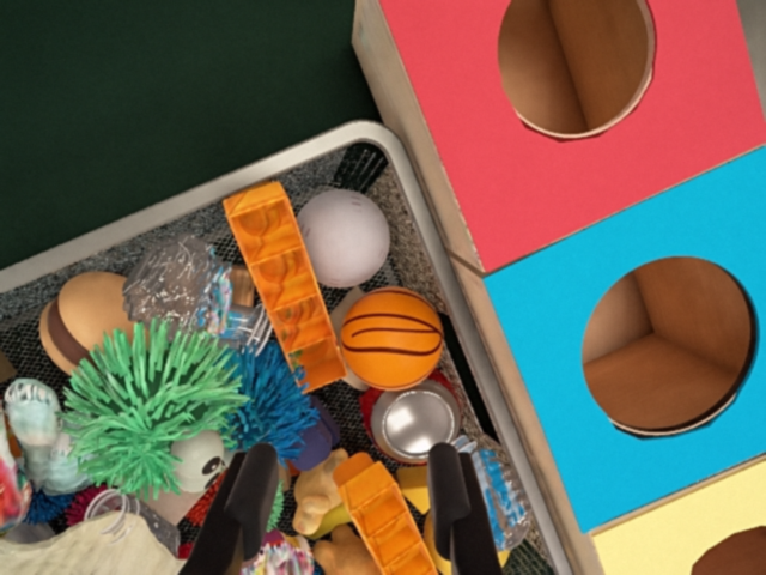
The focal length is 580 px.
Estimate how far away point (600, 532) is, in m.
0.267
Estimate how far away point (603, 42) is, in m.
0.312
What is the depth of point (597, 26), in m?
0.311
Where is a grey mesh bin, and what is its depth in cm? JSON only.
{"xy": [285, 162], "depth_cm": 29.5}
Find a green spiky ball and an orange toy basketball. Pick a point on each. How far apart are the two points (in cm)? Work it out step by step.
Green spiky ball: at (133, 410), depth ≈ 27.6 cm
Orange toy basketball: at (394, 347), depth ≈ 30.9 cm
Difference in the image plane ≈ 12.8 cm
Depth difference = 30.9 - 27.6 = 3.3 cm
Straight-line distance = sqrt(difference in the image plane^2 + depth difference^2) = sqrt(12.8^2 + 3.3^2) = 13.2 cm
